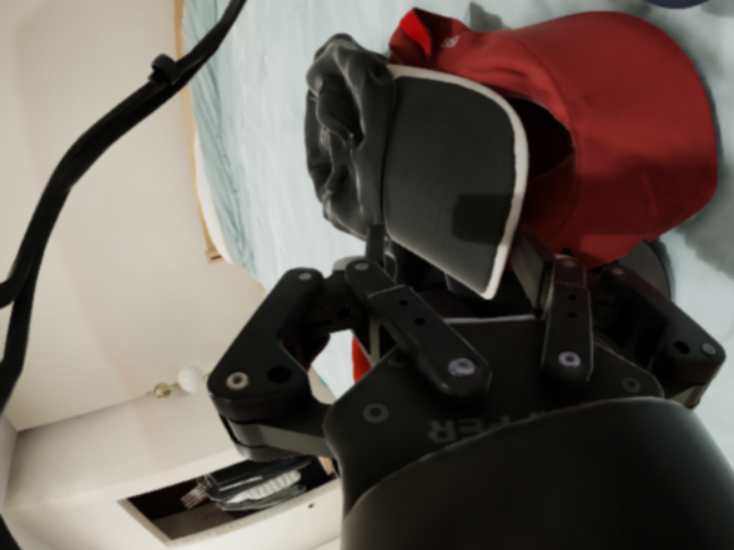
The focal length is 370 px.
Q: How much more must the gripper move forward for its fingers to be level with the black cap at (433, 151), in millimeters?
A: 27 mm or so.
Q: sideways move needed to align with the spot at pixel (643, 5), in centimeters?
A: Roughly 11.5 cm right.
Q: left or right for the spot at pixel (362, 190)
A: Should be left.
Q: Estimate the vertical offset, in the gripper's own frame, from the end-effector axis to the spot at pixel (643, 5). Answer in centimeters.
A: The gripper should go 13.1 cm up.
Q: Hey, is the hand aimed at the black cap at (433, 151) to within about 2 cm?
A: No.
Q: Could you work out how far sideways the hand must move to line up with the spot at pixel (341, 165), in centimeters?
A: Estimate: 5.9 cm left.
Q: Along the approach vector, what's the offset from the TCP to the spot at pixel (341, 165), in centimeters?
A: The spot at pixel (341, 165) is 7.8 cm ahead.
